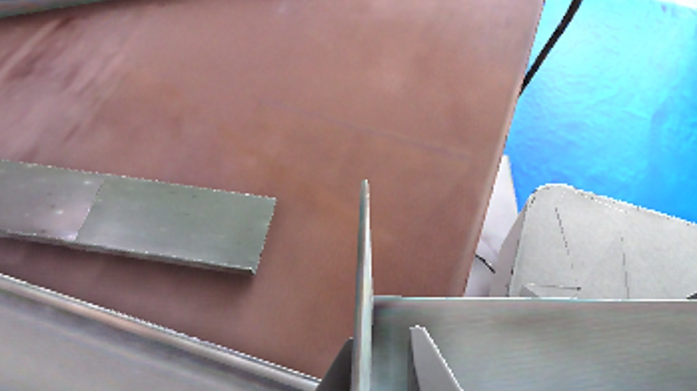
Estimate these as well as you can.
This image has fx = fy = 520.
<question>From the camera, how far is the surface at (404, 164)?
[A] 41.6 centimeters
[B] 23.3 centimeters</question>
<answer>[B]</answer>
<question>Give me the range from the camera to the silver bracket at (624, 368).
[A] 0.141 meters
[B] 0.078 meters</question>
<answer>[A]</answer>
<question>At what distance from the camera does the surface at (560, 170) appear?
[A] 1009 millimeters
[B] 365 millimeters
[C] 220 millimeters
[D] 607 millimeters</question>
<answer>[A]</answer>
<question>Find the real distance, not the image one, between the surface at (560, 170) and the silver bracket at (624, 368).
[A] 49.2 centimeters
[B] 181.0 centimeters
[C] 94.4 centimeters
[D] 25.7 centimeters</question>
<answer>[C]</answer>
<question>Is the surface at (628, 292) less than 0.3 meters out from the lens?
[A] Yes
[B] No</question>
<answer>[B]</answer>
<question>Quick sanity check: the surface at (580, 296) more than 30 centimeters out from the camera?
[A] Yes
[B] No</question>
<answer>[A]</answer>
